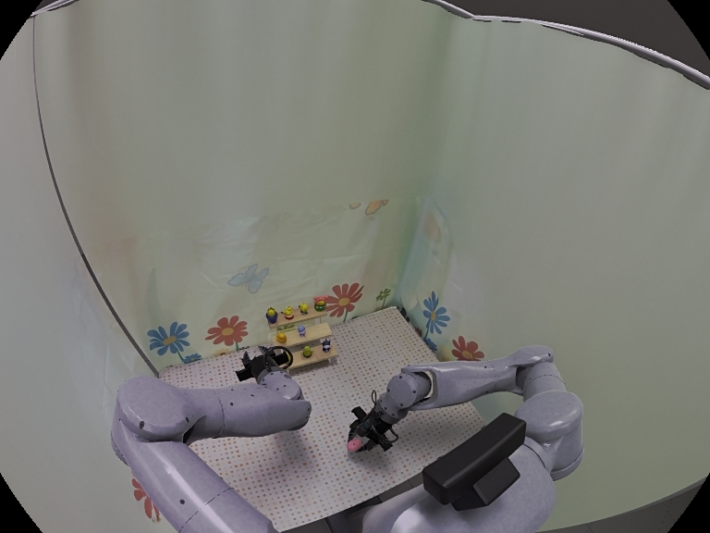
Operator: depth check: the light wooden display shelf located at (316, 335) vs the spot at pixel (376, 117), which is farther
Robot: the light wooden display shelf located at (316, 335)
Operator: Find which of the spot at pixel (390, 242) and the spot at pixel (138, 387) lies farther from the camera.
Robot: the spot at pixel (390, 242)
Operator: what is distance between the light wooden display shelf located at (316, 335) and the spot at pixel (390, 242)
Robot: ~40.1cm
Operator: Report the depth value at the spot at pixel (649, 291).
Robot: ~35.2cm
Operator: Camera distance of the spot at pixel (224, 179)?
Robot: ~56.6cm
